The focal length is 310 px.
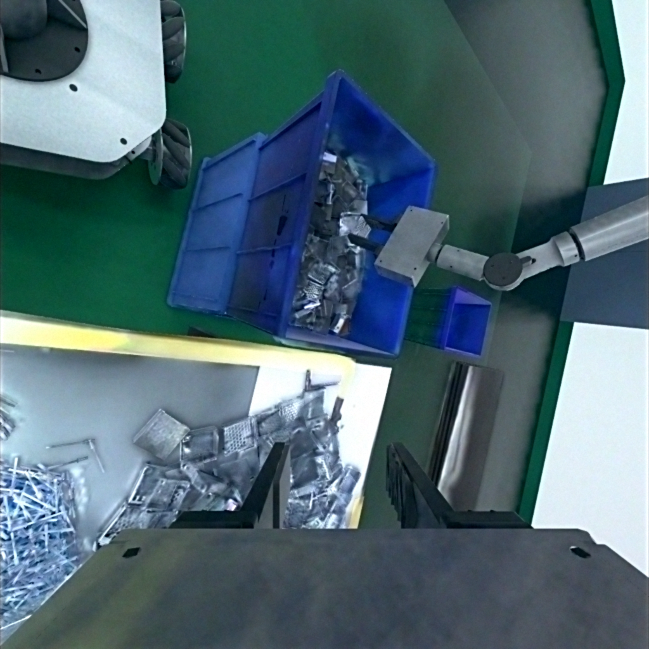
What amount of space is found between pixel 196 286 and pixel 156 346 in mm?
594

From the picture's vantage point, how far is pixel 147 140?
83.0cm

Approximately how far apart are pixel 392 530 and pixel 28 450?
370 millimetres

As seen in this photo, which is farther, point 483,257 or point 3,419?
point 483,257

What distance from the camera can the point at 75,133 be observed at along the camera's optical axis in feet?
2.038

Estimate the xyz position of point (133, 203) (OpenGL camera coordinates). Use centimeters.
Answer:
(-58.8, 37.1, -95.6)

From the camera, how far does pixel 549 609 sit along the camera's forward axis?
67 mm

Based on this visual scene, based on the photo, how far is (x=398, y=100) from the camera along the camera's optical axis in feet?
5.362

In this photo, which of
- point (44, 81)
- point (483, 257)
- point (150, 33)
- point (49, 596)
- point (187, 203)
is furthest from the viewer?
point (187, 203)

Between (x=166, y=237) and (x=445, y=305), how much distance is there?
54.31 inches

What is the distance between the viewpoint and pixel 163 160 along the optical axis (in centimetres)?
83.7

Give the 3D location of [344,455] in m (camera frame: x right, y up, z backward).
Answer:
(0.038, -0.247, -0.587)

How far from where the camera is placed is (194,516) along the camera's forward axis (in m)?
0.105

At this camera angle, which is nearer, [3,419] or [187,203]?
[3,419]

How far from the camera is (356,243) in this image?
0.667 meters

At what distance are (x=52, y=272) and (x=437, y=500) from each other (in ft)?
3.624

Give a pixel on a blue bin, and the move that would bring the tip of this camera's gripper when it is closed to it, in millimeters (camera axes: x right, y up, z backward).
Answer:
(440, 314), offset (633, 140, -1537)

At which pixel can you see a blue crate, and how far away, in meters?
[234,174], 0.855 meters

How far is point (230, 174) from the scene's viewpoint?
878 millimetres
